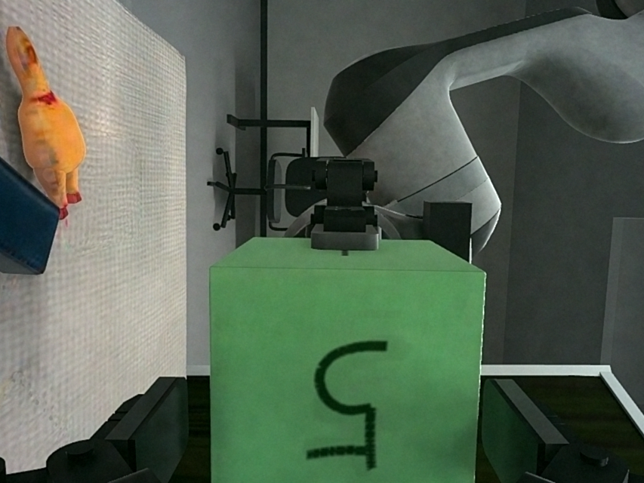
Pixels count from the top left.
Report the depth value at the spot at pixel x=281, y=408. Answer: 127mm from the camera.
Estimate the distance that separates the spot at pixel x=471, y=275 and the orange rubber chicken at x=51, y=159. Answer: Estimated: 383mm.
The spot at pixel x=543, y=19 — depth? Answer: The spot at pixel x=543, y=19 sits about 411mm away.
closest to cam between the orange rubber chicken at x=51, y=159 and the spot at pixel x=471, y=275? Answer: That's the spot at pixel x=471, y=275.
How far does the camera sit from the spot at pixel x=155, y=429? Answer: Around 118mm.
How far is the spot at pixel x=263, y=239 from where the picture was taken? Answer: That's 184mm.
